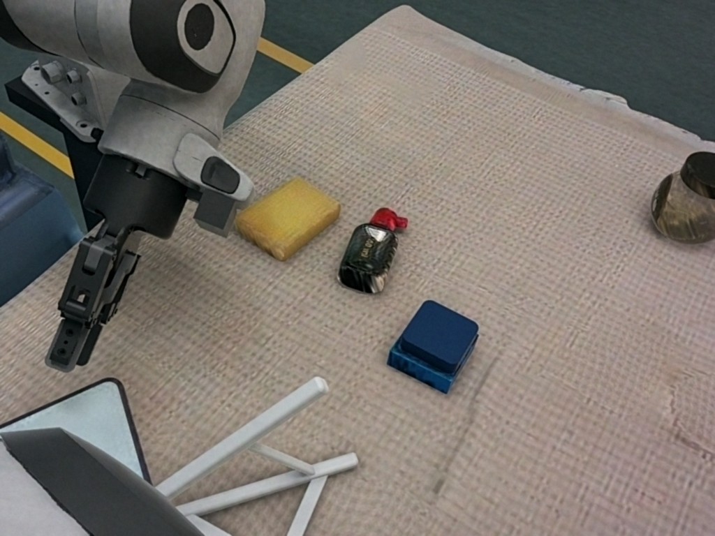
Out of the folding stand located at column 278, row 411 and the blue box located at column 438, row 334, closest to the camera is the folding stand.
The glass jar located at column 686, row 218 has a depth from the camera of 824 millimetres.
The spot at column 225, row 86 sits 594 millimetres from the camera.
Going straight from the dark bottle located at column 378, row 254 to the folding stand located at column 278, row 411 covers 281 millimetres.
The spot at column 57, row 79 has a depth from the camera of 853 millimetres.
